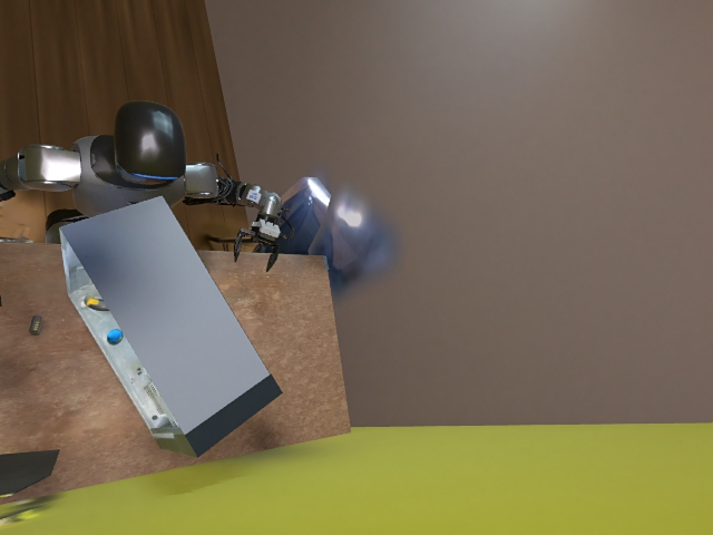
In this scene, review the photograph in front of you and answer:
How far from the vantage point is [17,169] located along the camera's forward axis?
742 mm

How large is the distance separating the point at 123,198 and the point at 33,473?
1.735ft

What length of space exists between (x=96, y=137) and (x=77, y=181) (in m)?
0.093

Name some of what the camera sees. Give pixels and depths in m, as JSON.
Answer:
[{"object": "dark flat panel", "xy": [13, 470], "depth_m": 0.736}, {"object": "open computer case", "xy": [173, 319], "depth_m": 0.696}]

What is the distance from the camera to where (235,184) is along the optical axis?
107.3 centimetres

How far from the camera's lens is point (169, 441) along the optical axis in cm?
80.2

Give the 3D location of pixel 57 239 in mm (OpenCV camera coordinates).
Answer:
(-777, -74, 1052)

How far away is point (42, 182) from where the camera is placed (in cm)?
73.4

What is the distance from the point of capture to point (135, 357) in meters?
1.005

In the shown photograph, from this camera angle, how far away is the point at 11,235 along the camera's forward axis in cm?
151.7

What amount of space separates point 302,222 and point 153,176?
0.660 metres

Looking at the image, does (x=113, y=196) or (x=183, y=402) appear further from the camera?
(x=113, y=196)

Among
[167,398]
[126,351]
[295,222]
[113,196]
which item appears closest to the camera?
[167,398]

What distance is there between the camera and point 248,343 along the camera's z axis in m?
0.752

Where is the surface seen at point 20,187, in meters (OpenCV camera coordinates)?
(-0.645, -0.153, 0.778)

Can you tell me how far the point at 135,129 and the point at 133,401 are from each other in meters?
0.649

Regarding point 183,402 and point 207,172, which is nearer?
point 183,402

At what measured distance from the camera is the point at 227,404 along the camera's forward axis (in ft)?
2.294
